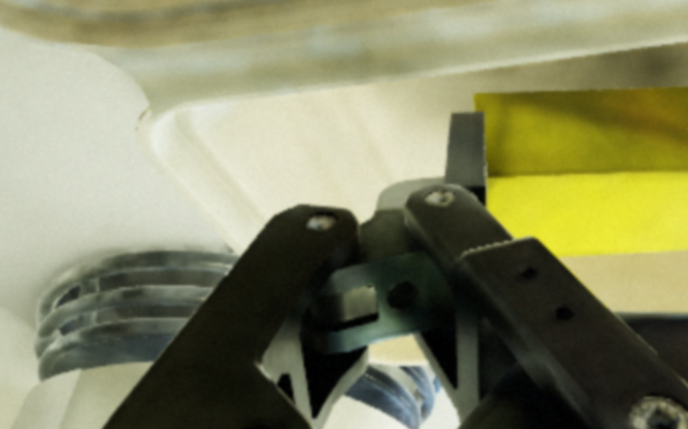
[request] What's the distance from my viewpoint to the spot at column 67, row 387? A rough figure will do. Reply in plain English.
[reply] Roughly 0.28 meters.
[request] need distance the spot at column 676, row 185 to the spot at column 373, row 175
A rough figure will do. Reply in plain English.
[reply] It's about 0.10 meters.
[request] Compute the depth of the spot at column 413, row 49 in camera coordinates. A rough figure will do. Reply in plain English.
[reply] It's 0.13 meters away.
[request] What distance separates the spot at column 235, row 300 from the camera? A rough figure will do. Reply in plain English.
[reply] Depth: 0.10 meters.
